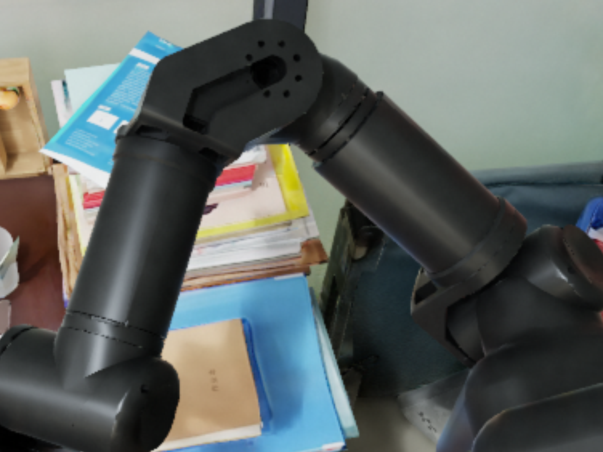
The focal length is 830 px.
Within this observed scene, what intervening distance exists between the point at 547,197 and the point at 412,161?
2.870 ft

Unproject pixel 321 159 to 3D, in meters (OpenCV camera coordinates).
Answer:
(0.016, -0.054, 0.672)

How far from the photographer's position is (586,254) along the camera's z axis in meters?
0.706

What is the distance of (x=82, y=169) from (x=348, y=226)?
1.947ft

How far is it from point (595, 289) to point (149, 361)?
359 mm

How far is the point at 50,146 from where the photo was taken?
91.9 centimetres

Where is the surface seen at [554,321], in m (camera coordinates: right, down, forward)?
(0.199, 0.076, 0.663)

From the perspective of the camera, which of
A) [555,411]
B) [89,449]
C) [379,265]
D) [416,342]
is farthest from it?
[416,342]

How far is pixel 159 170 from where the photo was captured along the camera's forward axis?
1.920 ft

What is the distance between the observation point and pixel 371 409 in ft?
6.127

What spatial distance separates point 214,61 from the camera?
573 millimetres

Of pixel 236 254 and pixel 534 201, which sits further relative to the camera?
pixel 534 201

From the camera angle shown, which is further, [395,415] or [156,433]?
[395,415]

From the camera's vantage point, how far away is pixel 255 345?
107.7 centimetres

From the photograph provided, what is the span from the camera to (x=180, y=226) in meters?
0.589

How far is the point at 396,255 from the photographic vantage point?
4.706 ft

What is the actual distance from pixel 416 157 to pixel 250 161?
37.1 cm
